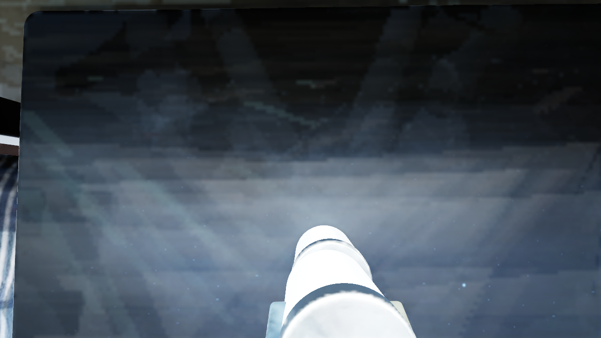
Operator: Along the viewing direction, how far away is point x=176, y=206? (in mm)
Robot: 295
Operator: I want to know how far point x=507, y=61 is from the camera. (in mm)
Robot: 297
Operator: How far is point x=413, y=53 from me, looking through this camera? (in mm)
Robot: 298
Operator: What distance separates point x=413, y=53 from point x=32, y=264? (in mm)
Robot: 338
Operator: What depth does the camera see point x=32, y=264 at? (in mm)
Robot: 294
